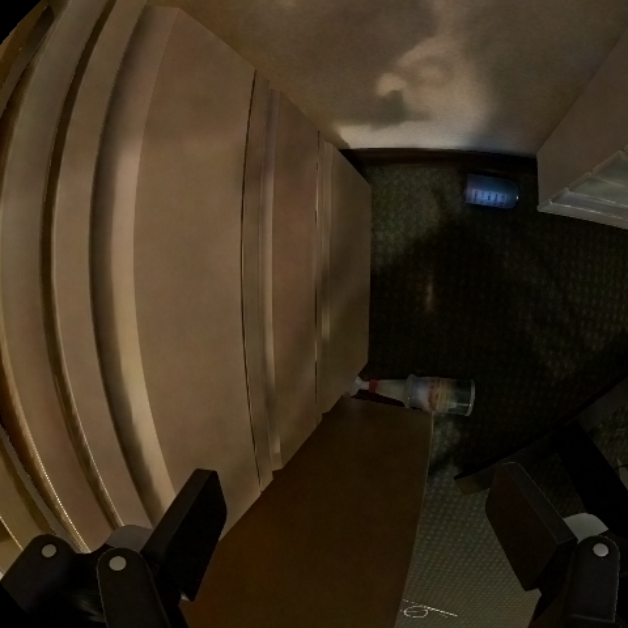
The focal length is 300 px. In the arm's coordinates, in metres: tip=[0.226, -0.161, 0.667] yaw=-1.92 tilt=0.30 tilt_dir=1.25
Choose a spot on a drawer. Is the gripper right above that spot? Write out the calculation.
Drawer: at (267, 281)
Where the gripper would land: (426, 298)
Offset right in the image ≈ -0.120 m
Offset up in the image ≈ 0.056 m
Image right, in the arm's axes = (cos(yaw), sin(yaw)) = (cos(-1.92), sin(-1.92)) = (-0.342, -0.940)
Image up, in the arm's axes = (-sin(yaw), cos(yaw)) = (0.940, -0.342)
Move = offset right * image right + offset up * image up = -0.120 * (-0.342, -0.940) + 0.056 * (0.940, -0.342) = (0.094, 0.094) m
Goal = tip + move = (0.226, -0.161) + (0.094, 0.094) = (0.320, -0.067) m
Distance to move = sqrt(0.094^2 + 0.094^2) = 0.133 m
Lined up (within 0.02 m)? 0.133 >= 0.02, so no
